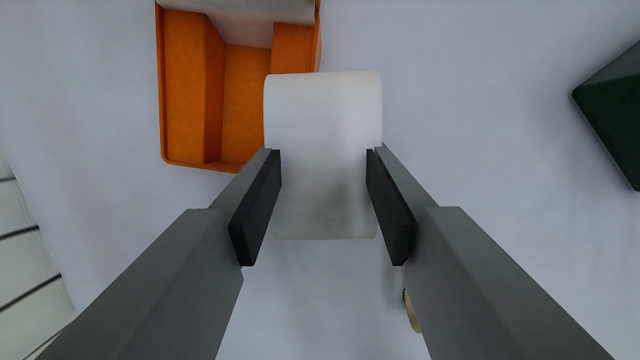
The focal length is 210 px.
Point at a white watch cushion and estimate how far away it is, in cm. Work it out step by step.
Position in the image: (332, 172)
Edges: (322, 72), (325, 239)
Span in pixels = √((325 − 322)² + (239 − 72)²) = 167 px
Physical span ≈ 6.4 cm
Distance from the camera = focal length × physical span / span in pixels = 210 × 6.4 / 167 = 8.0 cm
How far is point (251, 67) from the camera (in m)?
0.160
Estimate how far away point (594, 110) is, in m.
0.154
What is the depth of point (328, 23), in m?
0.162
